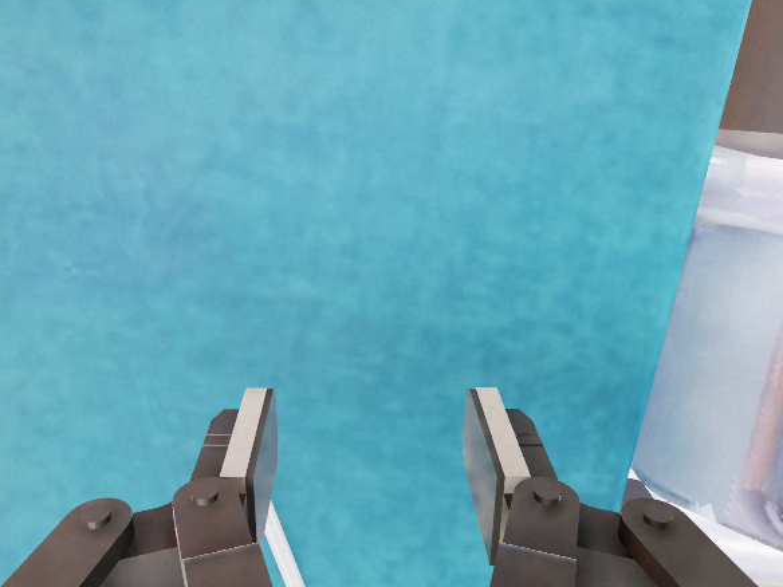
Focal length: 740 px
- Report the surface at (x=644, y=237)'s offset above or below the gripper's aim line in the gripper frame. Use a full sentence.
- The TCP, moving up or down in the tool frame to center on the surface at (x=644, y=237), needs to go 3 cm down.
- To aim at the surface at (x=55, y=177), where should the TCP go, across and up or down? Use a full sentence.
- For a straight-on approach to the surface at (x=55, y=177), shift the end effector 17 cm left and 0 cm up.
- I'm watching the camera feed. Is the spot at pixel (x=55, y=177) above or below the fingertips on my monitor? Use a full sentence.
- In the 2D image, the spot at pixel (x=55, y=177) is above the fingertips.
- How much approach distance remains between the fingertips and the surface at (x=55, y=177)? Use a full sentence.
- Measured along the approach axis, the fingertips are short of the surface at (x=55, y=177) by 25 cm.
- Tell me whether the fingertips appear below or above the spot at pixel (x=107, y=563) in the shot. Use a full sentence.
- The fingertips appear above the spot at pixel (x=107, y=563) in the shot.
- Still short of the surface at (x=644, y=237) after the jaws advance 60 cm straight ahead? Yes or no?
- No
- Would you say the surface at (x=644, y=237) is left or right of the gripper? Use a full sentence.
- Compared with the jaws, the surface at (x=644, y=237) is off to the right.
